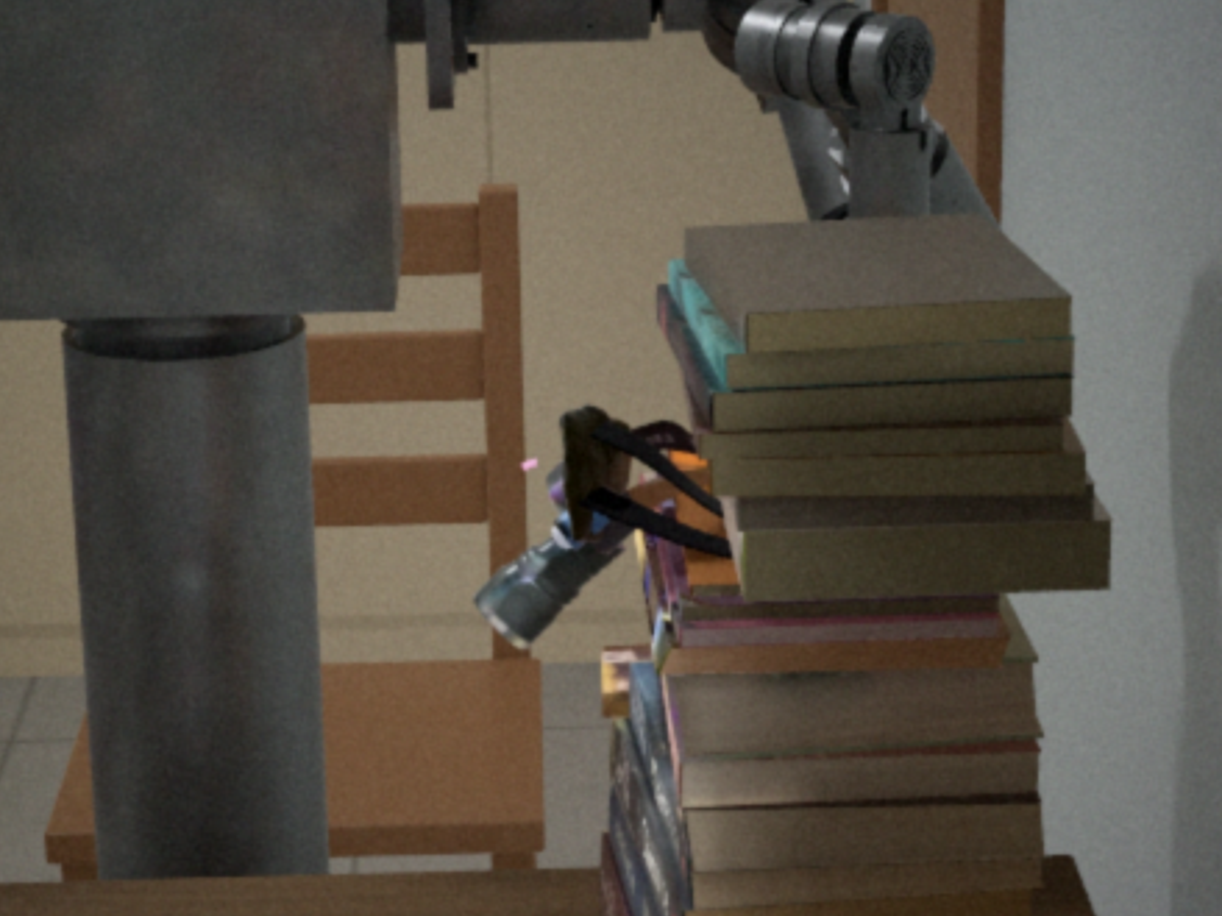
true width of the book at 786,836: 0.03 metres
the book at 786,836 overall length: 0.16 metres
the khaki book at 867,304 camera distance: 1.44 metres
